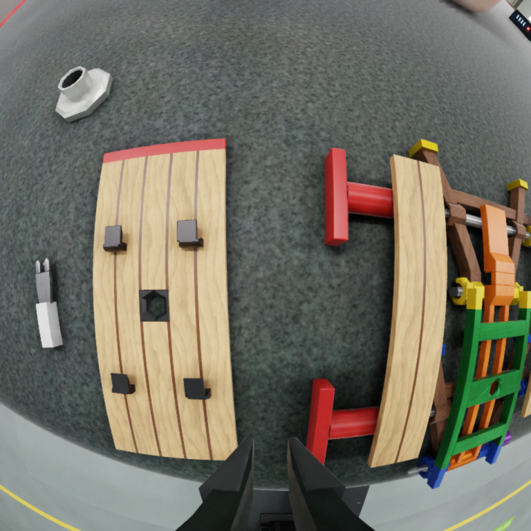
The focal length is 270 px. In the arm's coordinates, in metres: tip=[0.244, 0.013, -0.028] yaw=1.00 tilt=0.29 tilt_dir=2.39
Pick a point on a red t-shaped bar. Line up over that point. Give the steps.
Red t-shaped bar: pixel (336, 189)
Going straight down, the gripper lands at: (263, 402)
Error right in the picture ≈ 0.033 m
Error up in the picture ≈ 0.107 m
Picture right, in the arm's axes = (cos(yaw), sin(yaw)) = (cos(1.00), sin(1.00)) = (0.540, 0.841)
Picture up, in the arm's axes = (-sin(yaw), cos(yaw)) = (-0.841, 0.540)
Move = error right × picture right + error up × picture up = 0.033 × (0.540, 0.841) + 0.107 × (-0.841, 0.540) = (-0.072, 0.086) m
Goal = tip + move = (0.244, 0.013) + (-0.072, 0.086) = (0.172, 0.099) m
Distance to move = √((-0.072)² + 0.086²) = 0.112 m
Lined up before the move (within 0.02 m)? 0.112 ≥ 0.02, so no
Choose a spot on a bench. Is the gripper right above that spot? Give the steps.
Bench: pixel (420, 238)
Going straight down, the gripper lands at: (263, 402)
Error right in the picture ≈ 0.075 m
Error up in the picture ≈ 0.083 m
Picture right, in the arm's axes = (cos(yaw), sin(yaw)) = (cos(1.00), sin(1.00)) = (0.540, 0.841)
Picture up, in the arm's axes = (-sin(yaw), cos(yaw)) = (-0.841, 0.540)
Move = error right × picture right + error up × picture up = 0.075 × (0.540, 0.841) + 0.083 × (-0.841, 0.540) = (-0.029, 0.108) m
Goal = tip + move = (0.244, 0.013) + (-0.029, 0.108) = (0.215, 0.121) m
Distance to move = √((-0.029)² + 0.108²) = 0.112 m
Lined up (within 0.02 m)? 0.112 ≥ 0.02, so no
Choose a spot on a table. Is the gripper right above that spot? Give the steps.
Table: pixel (184, 243)
Going straight down, the gripper lands at: (263, 402)
Error right in the picture ≈ -0.037 m
Error up in the picture ≈ 0.081 m
Picture right, in the arm's axes = (cos(yaw), sin(yaw)) = (cos(1.00), sin(1.00)) = (0.540, 0.841)
Picture up, in the arm's axes = (-sin(yaw), cos(yaw)) = (-0.841, 0.540)
Move = error right × picture right + error up × picture up = -0.037 × (0.540, 0.841) + 0.081 × (-0.841, 0.540) = (-0.088, 0.013) m
Goal = tip + move = (0.244, 0.013) + (-0.088, 0.013) = (0.156, 0.026) m
Distance to move = √((-0.088)² + 0.013²) = 0.089 m
Lined up (within 0.02 m)? 0.089 ≥ 0.02, so no
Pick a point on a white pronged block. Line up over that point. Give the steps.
White pronged block: pixel (50, 323)
Going straight down, the gripper lands at: (263, 402)
Error right in the picture ≈ -0.123 m
Error up in the picture ≈ 0.036 m
Picture right, in the arm's axes = (cos(yaw), sin(yaw)) = (cos(1.00), sin(1.00)) = (0.540, 0.841)
Picture up, in the arm's axes = (-sin(yaw), cos(yaw)) = (-0.841, 0.540)
Move = error right × picture right + error up × picture up = -0.123 × (0.540, 0.841) + 0.036 × (-0.841, 0.540) = (-0.097, -0.084) m
Goal = tip + move = (0.244, 0.013) + (-0.097, -0.084) = (0.147, -0.071) m
Distance to move = √((-0.097)² + (-0.084)²) = 0.128 m
Lined up before the move (within 0.02 m)? 0.128 ≥ 0.02, so no
